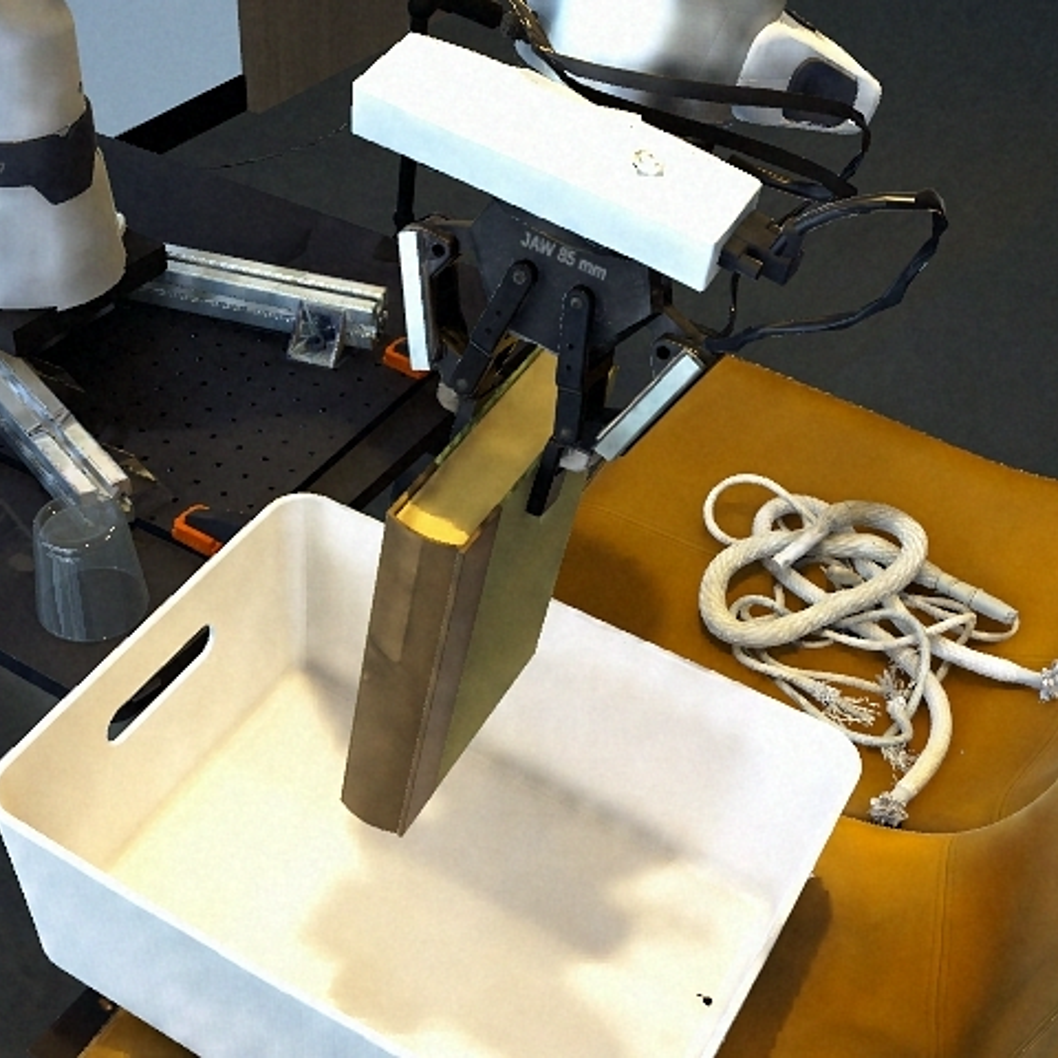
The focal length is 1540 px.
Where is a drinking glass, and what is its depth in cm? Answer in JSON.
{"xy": [89, 580], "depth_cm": 101.1}
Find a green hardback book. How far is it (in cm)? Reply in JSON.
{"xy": [408, 713], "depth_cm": 67.3}
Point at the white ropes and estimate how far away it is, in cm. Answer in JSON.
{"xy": [951, 624], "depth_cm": 110.3}
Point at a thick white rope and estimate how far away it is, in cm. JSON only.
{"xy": [843, 516], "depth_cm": 117.7}
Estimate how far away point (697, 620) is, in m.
1.147
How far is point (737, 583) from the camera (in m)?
1.186
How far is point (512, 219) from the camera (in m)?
0.596
